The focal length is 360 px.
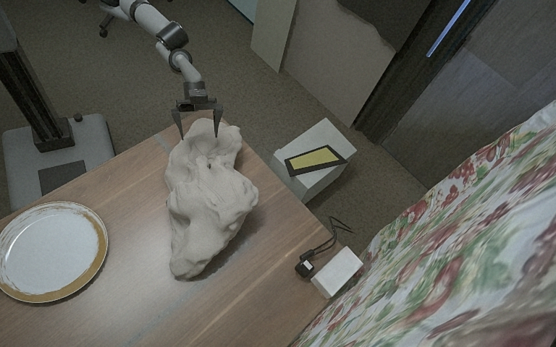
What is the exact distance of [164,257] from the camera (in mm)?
987

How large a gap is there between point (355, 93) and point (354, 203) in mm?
680

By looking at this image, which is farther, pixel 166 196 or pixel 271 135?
pixel 271 135

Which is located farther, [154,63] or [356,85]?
[154,63]

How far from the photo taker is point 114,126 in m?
2.138

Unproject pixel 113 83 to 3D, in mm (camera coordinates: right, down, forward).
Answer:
(-1031, -564, 2281)

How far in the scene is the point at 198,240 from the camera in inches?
37.17

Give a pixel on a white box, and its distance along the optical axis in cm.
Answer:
(313, 172), 187.8 cm

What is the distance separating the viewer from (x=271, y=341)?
938mm

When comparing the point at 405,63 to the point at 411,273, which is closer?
the point at 411,273

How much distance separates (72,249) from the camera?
95.0 centimetres

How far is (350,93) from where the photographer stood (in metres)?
2.286

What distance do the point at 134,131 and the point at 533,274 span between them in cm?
217.5

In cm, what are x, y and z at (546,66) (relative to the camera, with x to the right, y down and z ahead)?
(110.8, -44.4, 150.5)

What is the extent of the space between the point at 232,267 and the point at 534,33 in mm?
1500

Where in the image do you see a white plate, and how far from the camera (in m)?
[66, 262], 0.931 m

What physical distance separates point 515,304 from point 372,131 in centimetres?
220.1

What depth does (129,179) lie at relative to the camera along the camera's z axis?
1.074 meters

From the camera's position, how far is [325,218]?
211.4 cm
